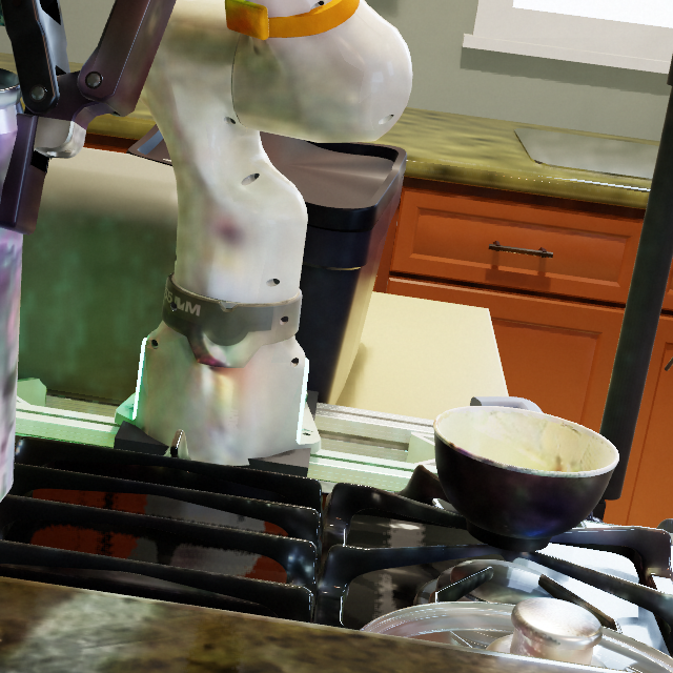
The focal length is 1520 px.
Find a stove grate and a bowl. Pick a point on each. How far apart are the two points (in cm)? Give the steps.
Stove grate: at (671, 612), depth ≈ 89.1 cm
Bowl: at (498, 475), depth ≈ 88.5 cm
Difference in the image plane ≈ 13.0 cm
Depth difference = 89.1 - 88.5 = 0.6 cm
Distance = sqrt(difference in the image plane^2 + depth difference^2) = sqrt(13.0^2 + 0.6^2) = 13.0 cm
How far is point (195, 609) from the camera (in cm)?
55.6
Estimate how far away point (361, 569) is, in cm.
90.2
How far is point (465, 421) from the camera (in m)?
0.974
